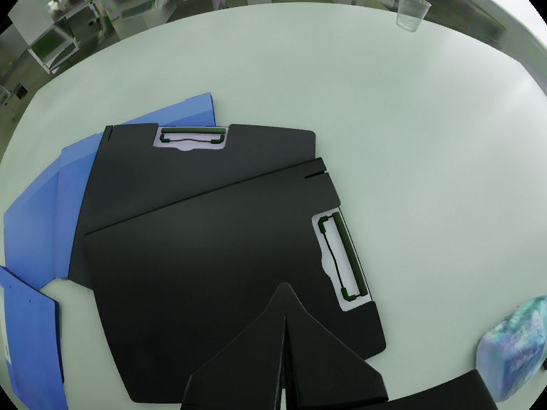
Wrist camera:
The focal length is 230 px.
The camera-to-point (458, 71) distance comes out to 0.366 meters.
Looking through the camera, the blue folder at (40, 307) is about 0.196 meters away.
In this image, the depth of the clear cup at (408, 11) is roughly 0.364 meters.
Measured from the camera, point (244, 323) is 0.201 meters away.
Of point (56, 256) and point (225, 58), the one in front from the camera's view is point (56, 256).
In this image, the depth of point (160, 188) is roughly 0.253 meters.
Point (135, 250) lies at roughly 0.221 meters from the camera.
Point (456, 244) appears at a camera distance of 0.229 meters.
